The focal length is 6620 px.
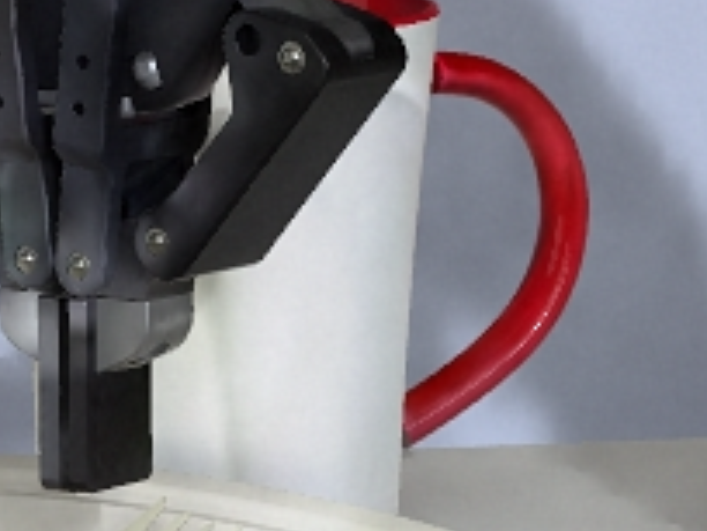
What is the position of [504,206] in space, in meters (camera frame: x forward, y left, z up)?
(3.171, -0.072, 0.028)

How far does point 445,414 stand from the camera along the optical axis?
1381 mm

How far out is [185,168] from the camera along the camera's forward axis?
124.8 cm

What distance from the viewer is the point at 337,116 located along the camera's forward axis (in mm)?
1214

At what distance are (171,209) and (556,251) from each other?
182 mm

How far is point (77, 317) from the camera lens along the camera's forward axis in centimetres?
124.1

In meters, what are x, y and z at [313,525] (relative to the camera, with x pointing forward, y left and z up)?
(1.294, 0.008, -0.051)

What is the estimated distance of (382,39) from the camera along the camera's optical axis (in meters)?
1.21

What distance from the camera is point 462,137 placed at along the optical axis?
316.0 cm

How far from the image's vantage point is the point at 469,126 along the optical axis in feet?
10.37

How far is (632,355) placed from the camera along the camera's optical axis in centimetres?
320.1

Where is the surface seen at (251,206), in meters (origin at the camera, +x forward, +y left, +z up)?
(1.219, 0.019, 0.011)

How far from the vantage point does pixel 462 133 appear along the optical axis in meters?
3.16
